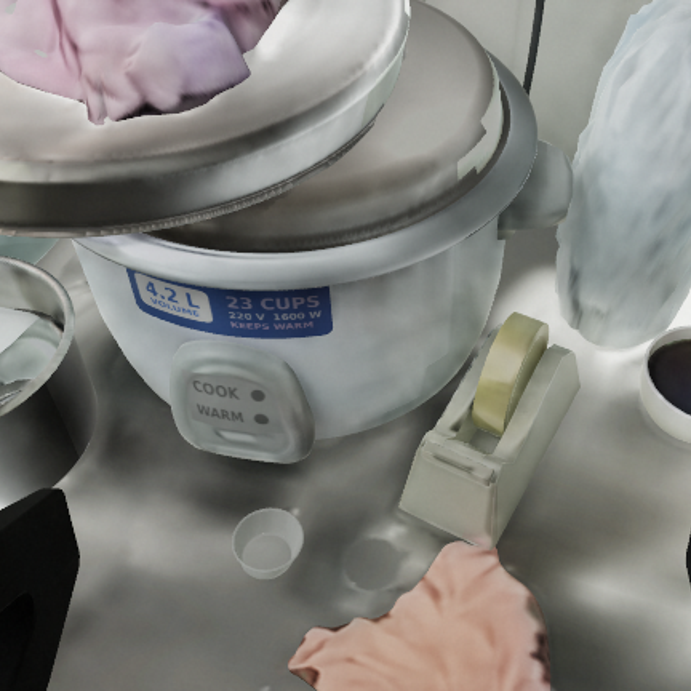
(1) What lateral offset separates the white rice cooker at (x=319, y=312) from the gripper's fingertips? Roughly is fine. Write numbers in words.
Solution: Five centimetres to the left.
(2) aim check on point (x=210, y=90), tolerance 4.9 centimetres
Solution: No.
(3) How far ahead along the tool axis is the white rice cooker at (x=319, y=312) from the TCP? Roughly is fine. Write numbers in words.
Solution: Thirty-nine centimetres.
